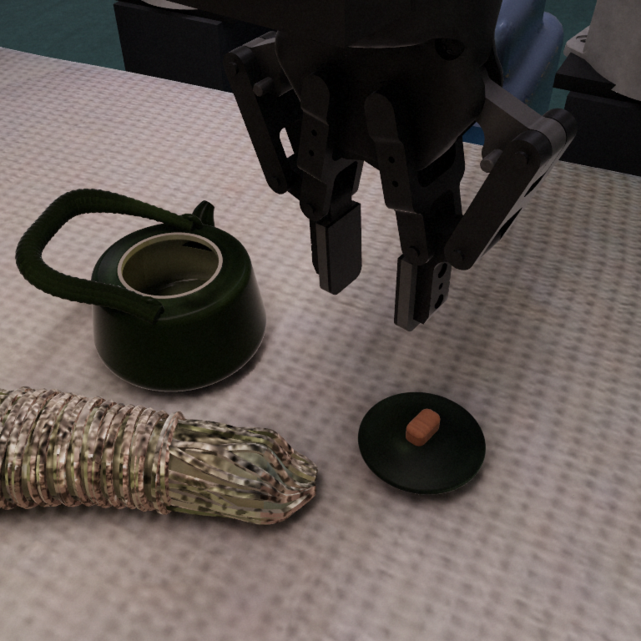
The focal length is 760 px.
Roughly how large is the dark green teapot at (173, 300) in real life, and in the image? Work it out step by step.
True size: about 13.7 cm
Opposite edges: (71, 190), (237, 369)
Size in the image = sqrt((237 - 71)^2 + (369 - 190)^2) = 244 px
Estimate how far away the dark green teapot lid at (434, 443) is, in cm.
36.5
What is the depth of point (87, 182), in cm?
57.5
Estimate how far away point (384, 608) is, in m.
0.321
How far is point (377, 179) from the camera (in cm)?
56.0
